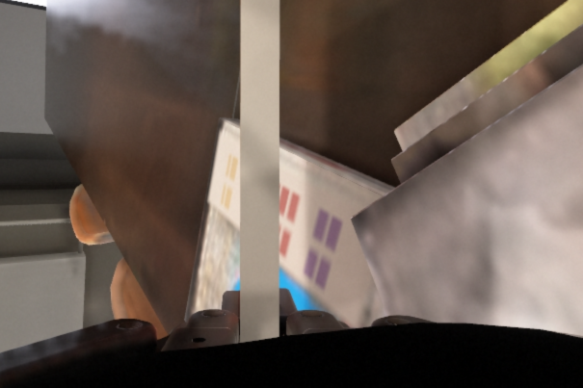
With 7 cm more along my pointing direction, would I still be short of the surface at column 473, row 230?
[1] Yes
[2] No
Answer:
2
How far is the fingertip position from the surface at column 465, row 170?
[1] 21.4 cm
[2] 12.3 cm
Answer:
2
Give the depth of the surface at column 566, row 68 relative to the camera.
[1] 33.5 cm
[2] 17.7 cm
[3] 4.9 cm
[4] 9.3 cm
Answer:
2
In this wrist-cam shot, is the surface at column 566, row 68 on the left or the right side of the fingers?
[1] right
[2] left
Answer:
1
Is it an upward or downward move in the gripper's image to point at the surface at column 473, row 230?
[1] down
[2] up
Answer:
2
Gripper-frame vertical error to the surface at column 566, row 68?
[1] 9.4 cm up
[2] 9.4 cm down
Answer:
1
